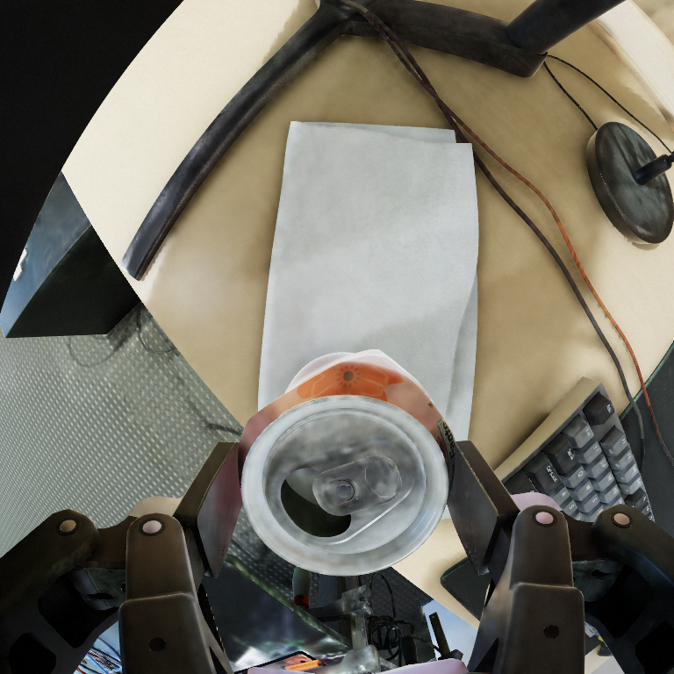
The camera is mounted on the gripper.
**Question:** you're the gripper. is the black cable @ x=542, y=239 less than 0.5 metres from your fingertips?
**Answer:** Yes

**Question:** you're the gripper. is the red cable @ x=373, y=23 less than 0.6 metres from your fingertips?
**Answer:** Yes

